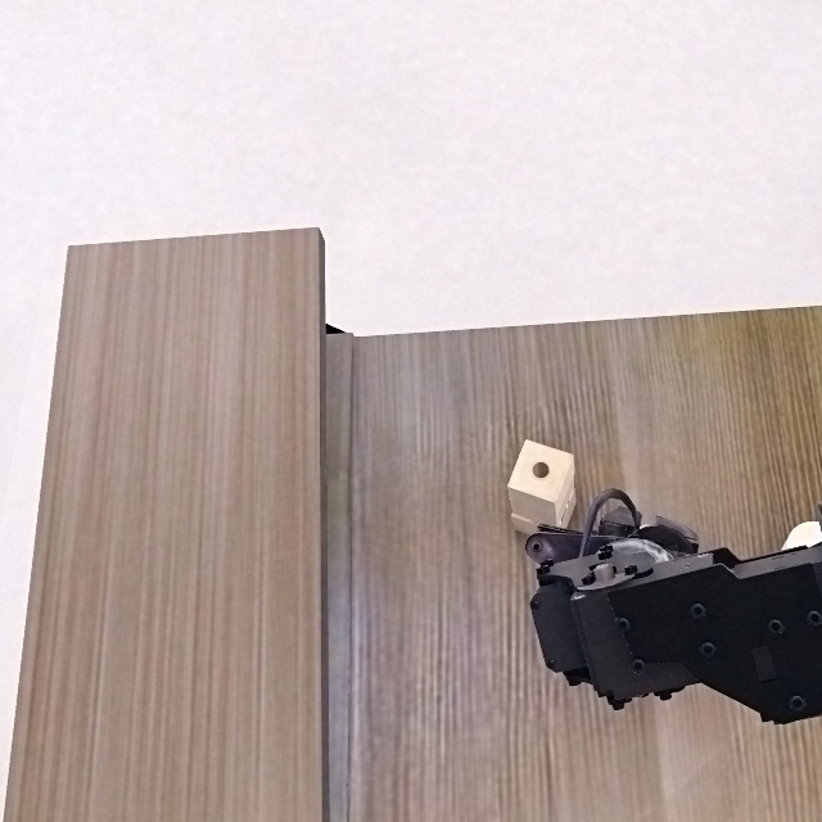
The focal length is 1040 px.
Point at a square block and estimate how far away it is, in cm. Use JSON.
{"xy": [540, 483], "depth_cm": 57.9}
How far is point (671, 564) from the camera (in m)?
0.35
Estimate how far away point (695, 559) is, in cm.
34.5
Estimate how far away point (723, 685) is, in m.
0.32
